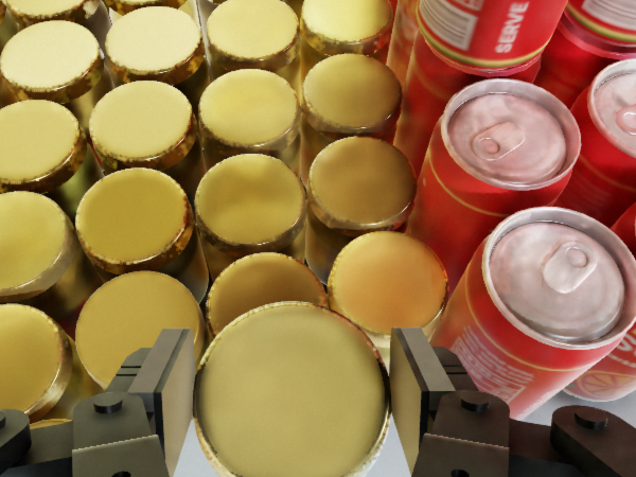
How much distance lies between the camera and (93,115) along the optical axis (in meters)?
0.297

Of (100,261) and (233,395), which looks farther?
(100,261)

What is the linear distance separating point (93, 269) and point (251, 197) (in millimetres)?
88

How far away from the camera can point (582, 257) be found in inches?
8.83

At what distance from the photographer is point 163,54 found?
31.7 cm

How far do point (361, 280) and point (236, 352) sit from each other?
0.362 feet

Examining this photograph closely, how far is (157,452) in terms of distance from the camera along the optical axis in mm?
88

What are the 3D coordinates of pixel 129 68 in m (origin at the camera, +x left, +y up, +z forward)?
(0.094, 0.085, 0.312)

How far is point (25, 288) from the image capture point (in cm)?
25.6

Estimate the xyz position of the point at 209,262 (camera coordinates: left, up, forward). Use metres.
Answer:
(0.053, -0.012, 0.305)

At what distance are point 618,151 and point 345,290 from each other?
0.394ft

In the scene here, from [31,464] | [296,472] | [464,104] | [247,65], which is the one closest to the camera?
[31,464]

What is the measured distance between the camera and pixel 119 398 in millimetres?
110

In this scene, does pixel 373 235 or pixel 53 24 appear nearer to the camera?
pixel 373 235

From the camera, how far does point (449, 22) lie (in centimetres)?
24.3

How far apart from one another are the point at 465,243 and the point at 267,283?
87mm

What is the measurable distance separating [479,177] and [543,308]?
5.4cm

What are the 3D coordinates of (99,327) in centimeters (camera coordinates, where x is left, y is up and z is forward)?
(8.7, -3.5, 24.6)

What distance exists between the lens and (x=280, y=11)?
336 mm

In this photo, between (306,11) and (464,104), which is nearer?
(464,104)

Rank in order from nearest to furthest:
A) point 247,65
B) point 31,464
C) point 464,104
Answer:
point 31,464
point 464,104
point 247,65

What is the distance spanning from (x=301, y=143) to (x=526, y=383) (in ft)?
0.568

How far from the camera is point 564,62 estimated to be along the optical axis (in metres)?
0.283
